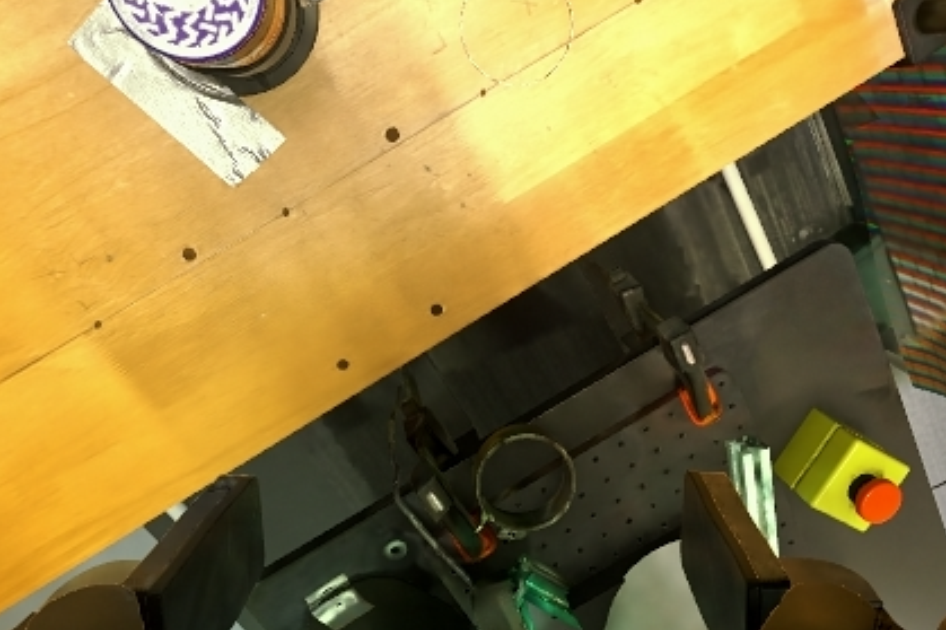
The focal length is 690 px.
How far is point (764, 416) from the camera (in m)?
0.63
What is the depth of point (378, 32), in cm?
45.3
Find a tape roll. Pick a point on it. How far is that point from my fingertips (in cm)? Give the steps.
Where the fingertips would meet: at (475, 490), depth ≈ 15.1 cm
Tape roll: at (561, 502), depth ≈ 57.1 cm
Ahead = object depth - fingertip depth = 57.1 - 15.1 = 42.0 cm
Right of the fingertips ≈ 5.5 cm
Down from the fingertips ≈ 14.1 cm
Straight-line distance = sqrt(ahead^2 + right^2 + down^2) = sqrt(42.0^2 + 5.5^2 + 14.1^2) = 44.6 cm
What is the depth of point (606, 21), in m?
0.48
